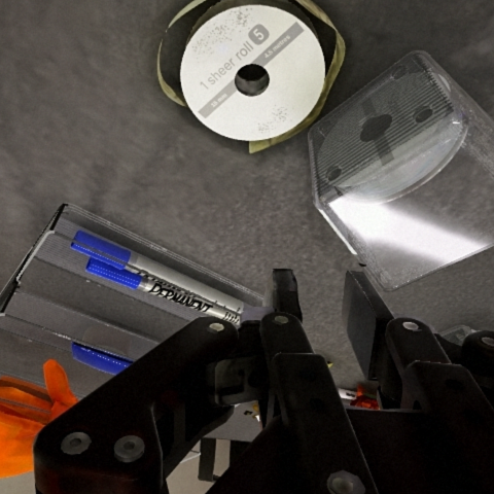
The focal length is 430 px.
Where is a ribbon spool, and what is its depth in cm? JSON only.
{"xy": [230, 27], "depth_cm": 22.3}
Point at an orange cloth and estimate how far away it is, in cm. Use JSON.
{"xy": [4, 434], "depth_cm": 37.0}
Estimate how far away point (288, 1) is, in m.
0.231
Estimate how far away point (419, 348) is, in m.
0.108
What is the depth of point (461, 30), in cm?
24.0
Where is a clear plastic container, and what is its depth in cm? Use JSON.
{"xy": [448, 165], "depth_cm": 19.8}
